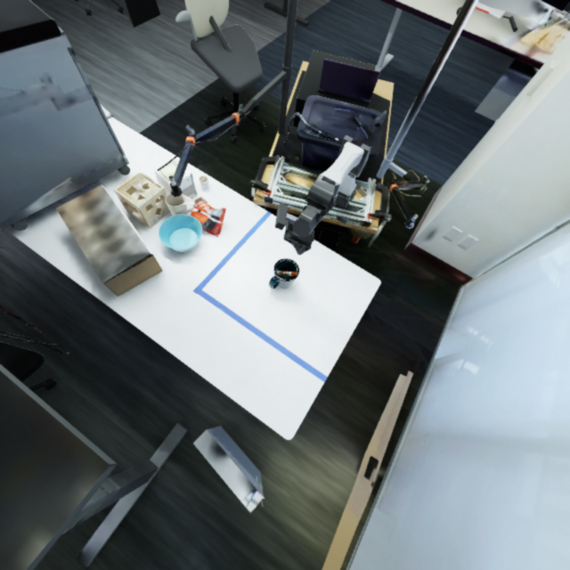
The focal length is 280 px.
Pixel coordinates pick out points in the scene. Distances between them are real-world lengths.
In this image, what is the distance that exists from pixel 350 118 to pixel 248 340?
3.687ft

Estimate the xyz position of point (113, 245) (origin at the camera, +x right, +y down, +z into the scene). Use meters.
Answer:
(-0.639, -0.148, 1.061)

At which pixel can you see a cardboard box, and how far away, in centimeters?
(121, 247), 105.9 centimeters

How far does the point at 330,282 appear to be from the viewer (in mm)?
1243

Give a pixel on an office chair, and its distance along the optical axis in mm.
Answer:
[244, 69], 2143 mm

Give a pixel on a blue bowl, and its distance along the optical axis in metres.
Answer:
[187,238], 1.261 metres

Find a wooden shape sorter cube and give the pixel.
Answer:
(150, 207)

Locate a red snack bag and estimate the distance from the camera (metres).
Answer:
(207, 215), 1.237 metres

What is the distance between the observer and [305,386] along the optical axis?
3.450 feet

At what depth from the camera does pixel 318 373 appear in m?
1.076

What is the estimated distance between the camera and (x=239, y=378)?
1.041 meters

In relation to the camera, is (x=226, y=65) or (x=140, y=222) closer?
(x=140, y=222)

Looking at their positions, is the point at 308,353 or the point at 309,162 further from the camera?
the point at 309,162

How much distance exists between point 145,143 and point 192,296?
908mm

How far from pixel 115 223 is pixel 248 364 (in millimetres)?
745

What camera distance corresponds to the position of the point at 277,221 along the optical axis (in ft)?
2.883

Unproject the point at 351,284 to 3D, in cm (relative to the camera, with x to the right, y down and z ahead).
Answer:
(29.1, -0.2, 125.0)

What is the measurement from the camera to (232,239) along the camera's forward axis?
128.6 cm

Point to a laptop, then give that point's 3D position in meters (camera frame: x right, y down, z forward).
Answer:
(339, 82), at (0.267, -0.987, 1.387)

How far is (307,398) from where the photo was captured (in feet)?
3.397

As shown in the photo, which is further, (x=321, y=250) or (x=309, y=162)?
(x=309, y=162)

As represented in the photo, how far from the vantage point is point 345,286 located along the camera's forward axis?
4.078 feet

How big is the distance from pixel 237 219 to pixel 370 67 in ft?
3.938
